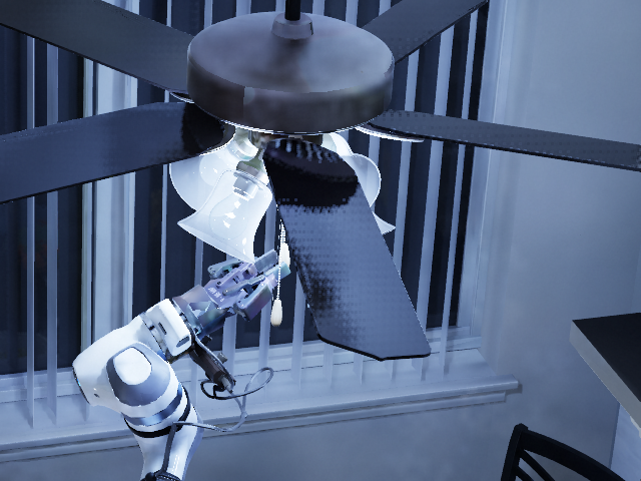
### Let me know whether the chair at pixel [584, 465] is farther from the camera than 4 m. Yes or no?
Yes

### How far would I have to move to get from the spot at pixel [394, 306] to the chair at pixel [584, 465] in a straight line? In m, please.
2.19 m

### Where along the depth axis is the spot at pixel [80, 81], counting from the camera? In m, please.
4.44 m

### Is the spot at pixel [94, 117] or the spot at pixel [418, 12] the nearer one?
The spot at pixel [94, 117]

